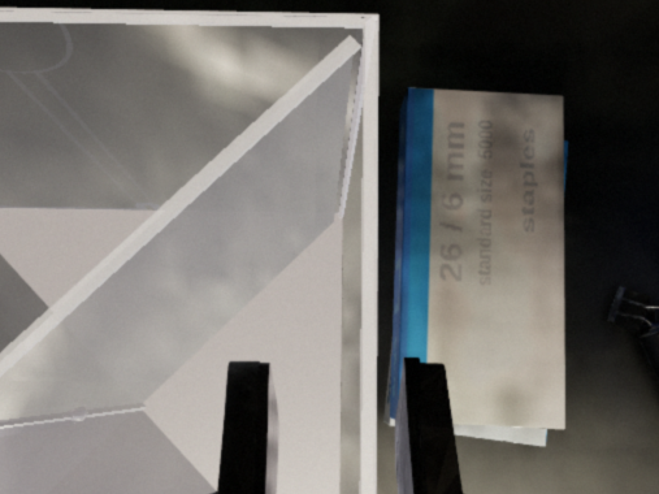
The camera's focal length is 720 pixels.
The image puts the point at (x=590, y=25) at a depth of 299 mm.
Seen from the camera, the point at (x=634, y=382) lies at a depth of 272 mm.
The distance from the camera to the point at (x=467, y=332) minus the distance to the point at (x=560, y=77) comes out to -63 mm.
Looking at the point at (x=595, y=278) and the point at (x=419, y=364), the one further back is the point at (x=595, y=278).
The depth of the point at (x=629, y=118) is 292 mm.
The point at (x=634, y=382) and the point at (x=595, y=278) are 41 mm apart.
